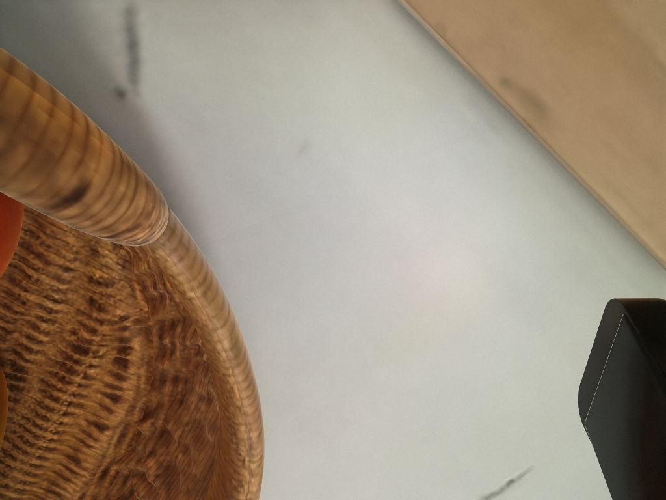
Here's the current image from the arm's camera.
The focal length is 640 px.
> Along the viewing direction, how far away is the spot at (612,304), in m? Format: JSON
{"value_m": 0.081}
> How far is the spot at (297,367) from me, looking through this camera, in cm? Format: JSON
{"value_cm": 27.8}
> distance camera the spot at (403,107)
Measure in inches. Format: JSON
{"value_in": 9.3}
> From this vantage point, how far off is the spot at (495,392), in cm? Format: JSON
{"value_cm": 29.9}
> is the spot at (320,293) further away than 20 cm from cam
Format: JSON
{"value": true}
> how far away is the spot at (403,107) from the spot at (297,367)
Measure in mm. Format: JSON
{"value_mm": 118}
